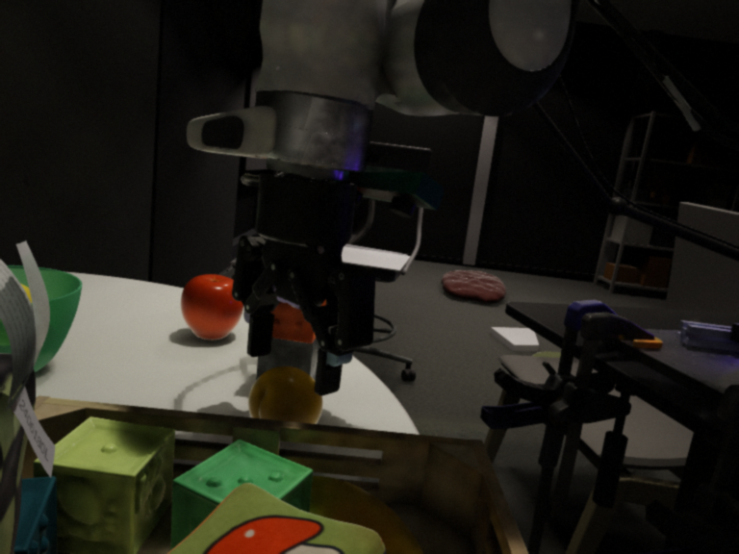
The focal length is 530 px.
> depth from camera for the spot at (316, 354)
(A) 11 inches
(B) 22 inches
B
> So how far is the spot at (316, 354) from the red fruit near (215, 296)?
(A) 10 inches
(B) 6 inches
B
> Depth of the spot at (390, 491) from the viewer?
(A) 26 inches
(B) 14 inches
B
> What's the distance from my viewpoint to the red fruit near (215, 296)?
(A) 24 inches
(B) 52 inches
A
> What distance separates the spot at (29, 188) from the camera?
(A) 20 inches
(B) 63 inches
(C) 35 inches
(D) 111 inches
B
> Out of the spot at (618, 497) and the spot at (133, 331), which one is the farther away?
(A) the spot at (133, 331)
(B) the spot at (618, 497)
B
